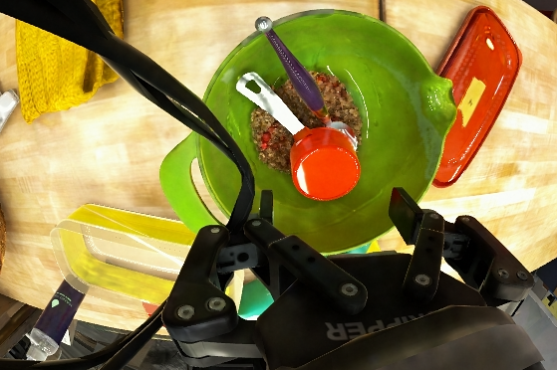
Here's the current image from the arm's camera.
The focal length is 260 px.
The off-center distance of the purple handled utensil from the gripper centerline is 0.02 m to the left.
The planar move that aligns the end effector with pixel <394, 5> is 0.08 m to the right and 0.17 m up.
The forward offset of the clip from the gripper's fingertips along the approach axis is 0.05 m.
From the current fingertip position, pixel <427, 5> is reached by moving 0.13 m to the right, 0.18 m up and 0.11 m forward.
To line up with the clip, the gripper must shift left.
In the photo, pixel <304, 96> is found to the left of the gripper.
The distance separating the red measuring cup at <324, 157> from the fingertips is 0.05 m.
